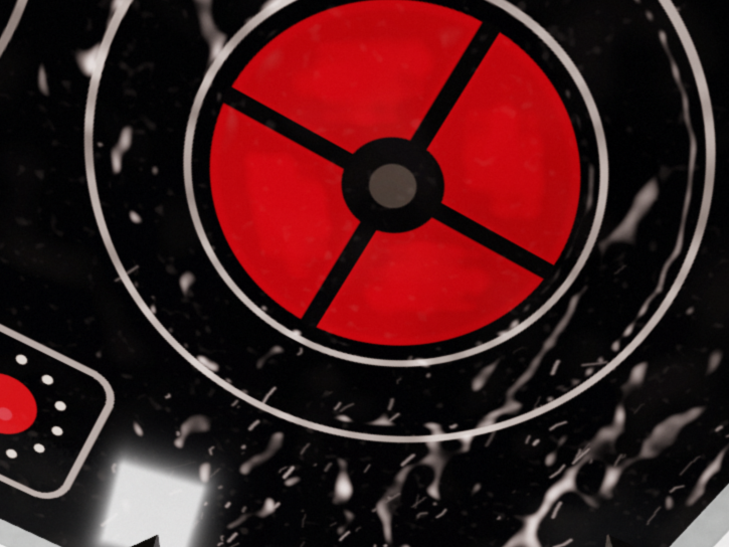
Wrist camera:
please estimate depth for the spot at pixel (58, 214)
183 millimeters
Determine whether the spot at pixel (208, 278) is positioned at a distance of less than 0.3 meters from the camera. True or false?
True
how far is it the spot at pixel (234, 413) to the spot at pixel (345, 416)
19 millimeters
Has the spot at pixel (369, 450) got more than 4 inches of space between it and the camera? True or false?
True
